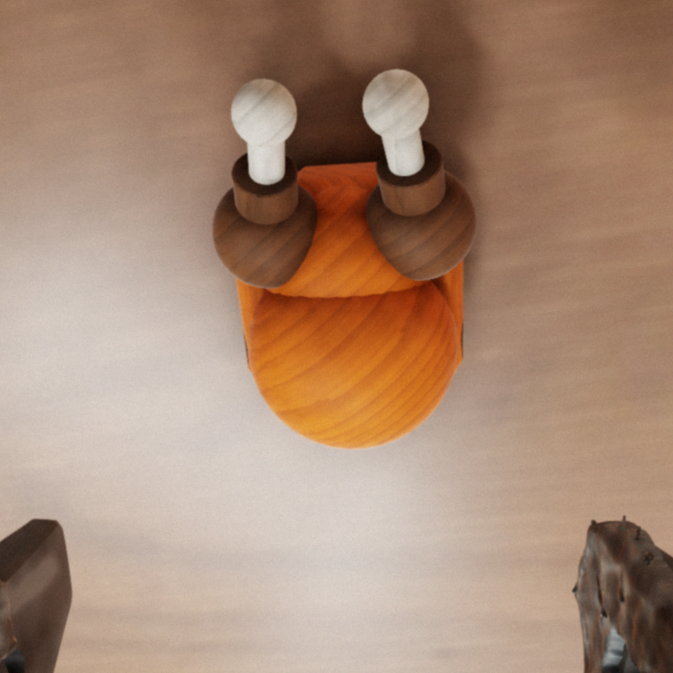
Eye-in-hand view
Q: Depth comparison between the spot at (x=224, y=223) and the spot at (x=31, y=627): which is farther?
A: spot at (x=224, y=223)
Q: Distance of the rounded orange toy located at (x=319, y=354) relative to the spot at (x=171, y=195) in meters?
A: 0.058
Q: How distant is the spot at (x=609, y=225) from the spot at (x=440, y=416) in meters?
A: 0.061
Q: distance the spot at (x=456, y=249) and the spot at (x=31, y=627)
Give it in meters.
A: 0.085
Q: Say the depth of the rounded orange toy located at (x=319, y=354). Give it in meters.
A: 0.123
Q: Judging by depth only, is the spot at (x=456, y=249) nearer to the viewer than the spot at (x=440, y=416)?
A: Yes
